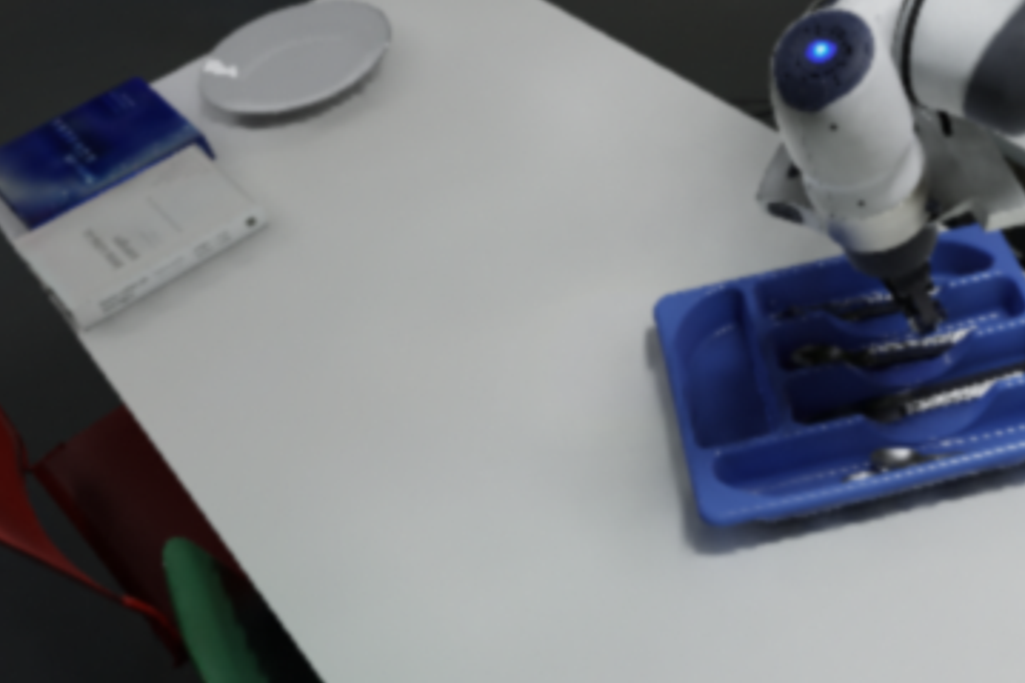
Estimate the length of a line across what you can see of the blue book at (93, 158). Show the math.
True size ≈ 23.3 cm
Edges: (6, 202), (182, 114)
Size in the image = √((182 − 6)² + (202 − 114)²) = 197 px
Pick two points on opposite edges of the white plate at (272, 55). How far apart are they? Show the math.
True size ≈ 26.5 cm
Edges: (200, 89), (390, 25)
Size in the image = √((390 − 200)² + (89 − 25)²) = 200 px
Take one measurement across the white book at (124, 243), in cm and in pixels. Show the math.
True size ≈ 24.0 cm
Edges: (46, 288), (235, 180)
Size in the image = √((235 − 46)² + (288 − 180)²) = 218 px
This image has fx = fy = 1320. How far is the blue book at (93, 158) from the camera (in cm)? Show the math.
Depth = focal length × true size ÷ size in the image = 1320 × 23.3 ÷ 197 = 156.1 cm
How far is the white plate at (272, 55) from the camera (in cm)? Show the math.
Depth = focal length × true size ÷ size in the image = 1320 × 26.5 ÷ 200 = 174.9 cm
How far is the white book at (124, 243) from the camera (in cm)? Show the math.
Depth = focal length × true size ÷ size in the image = 1320 × 24.0 ÷ 218 = 145.3 cm
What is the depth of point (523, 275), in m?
1.415
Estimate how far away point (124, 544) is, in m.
1.633
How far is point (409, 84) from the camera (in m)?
1.722
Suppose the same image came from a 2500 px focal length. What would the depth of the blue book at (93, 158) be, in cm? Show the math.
Depth = focal length × true size ÷ size in the image = 2500 × 23.3 ÷ 197 = 295.7 cm
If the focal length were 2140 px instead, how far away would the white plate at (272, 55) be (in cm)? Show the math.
Depth = focal length × true size ÷ size in the image = 2140 × 26.5 ÷ 200 = 283.6 cm
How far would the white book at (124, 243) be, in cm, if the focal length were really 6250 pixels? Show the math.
Depth = focal length × true size ÷ size in the image = 6250 × 24.0 ÷ 218 = 688.1 cm
